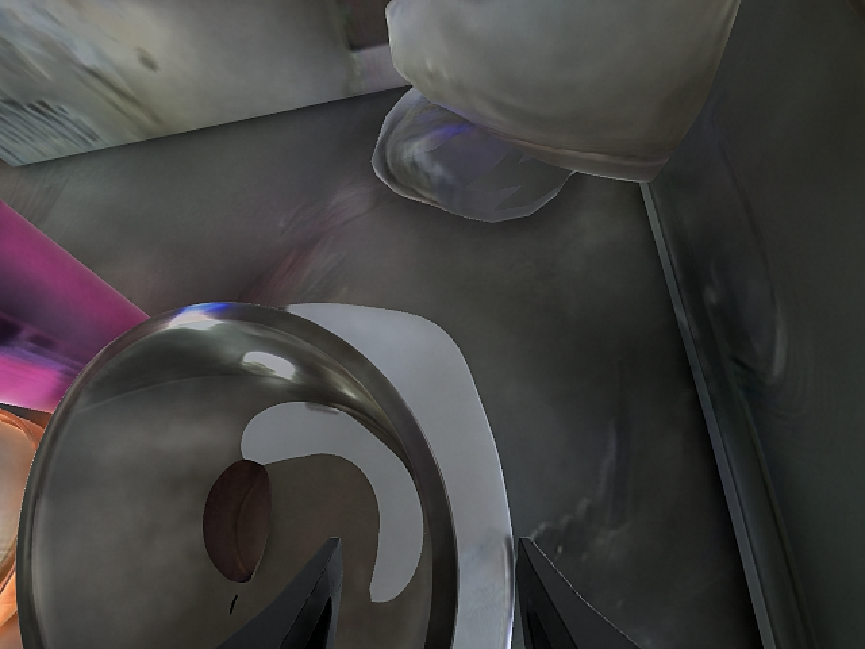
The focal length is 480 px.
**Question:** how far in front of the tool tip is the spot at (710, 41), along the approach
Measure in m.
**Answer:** 0.083

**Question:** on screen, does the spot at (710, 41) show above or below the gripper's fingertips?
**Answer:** above

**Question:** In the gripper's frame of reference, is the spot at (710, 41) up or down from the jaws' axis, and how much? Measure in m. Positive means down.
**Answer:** -0.143

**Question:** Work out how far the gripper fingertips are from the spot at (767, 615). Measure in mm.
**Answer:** 136

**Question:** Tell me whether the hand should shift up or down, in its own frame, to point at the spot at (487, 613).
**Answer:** down

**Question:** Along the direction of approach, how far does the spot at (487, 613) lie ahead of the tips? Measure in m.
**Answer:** 0.018

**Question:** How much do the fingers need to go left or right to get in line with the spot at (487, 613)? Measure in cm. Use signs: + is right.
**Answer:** +2.0

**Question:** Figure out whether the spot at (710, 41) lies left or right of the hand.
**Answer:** right

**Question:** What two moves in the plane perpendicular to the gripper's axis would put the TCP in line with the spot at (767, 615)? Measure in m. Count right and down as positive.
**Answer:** (+0.123, +0.052)

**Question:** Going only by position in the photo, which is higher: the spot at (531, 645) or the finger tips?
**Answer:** the finger tips

